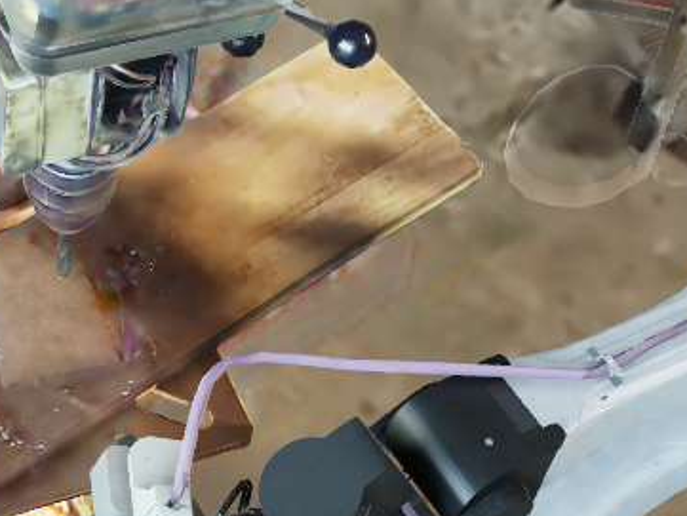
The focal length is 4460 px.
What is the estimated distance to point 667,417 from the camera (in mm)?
2569

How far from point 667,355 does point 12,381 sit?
398mm

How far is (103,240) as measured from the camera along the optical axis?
105.24 inches

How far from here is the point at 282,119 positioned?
274.0 centimetres

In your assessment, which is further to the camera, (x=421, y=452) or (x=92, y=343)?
(x=92, y=343)

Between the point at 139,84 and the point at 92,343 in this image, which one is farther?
the point at 92,343

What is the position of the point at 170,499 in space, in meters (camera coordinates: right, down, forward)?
(-0.090, 0.126, 2.326)

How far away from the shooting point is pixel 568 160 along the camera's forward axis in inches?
158.00

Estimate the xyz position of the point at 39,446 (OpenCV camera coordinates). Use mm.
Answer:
(-176, 109, 2587)

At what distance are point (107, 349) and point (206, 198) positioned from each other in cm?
12.6

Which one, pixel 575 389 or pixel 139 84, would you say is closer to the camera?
pixel 139 84

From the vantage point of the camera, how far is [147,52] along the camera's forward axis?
2.243m

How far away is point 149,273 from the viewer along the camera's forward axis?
2664mm

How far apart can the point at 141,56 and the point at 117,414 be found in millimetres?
430

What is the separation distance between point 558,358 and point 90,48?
1.236ft

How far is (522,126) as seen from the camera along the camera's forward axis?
403.7 cm

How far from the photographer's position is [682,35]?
152.79 inches
